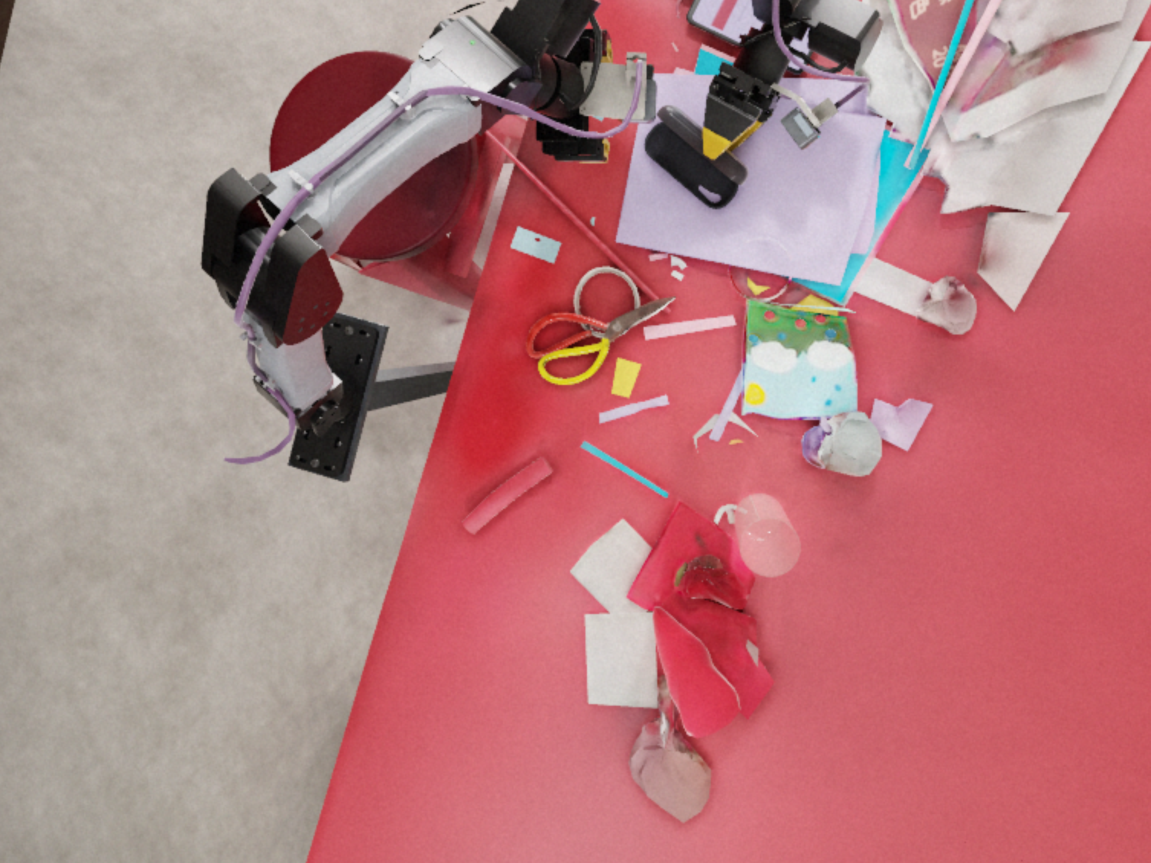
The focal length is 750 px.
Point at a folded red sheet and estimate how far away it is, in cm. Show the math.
Position in the image: (719, 672)
Endpoints: (660, 658), (756, 630)
Size in the image = √((756 − 660)² + (658 − 630)²) = 100 px
Real size ≈ 12.7 cm
Depth = focal length × real size / size in the image = 750 × 12.7 / 100 = 95.2 cm
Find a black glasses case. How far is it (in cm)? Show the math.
Position in the image: (680, 142)
Endpoints: (655, 125), (736, 193)
Size in the image = √((736 − 655)² + (193 − 125)²) = 106 px
Real size ≈ 13.1 cm
Depth = focal length × real size / size in the image = 750 × 13.1 / 106 = 92.7 cm
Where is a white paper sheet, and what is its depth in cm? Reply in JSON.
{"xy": [1067, 132], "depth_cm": 90.4}
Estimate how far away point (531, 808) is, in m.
0.99
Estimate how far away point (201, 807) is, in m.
1.80
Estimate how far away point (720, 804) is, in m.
0.97
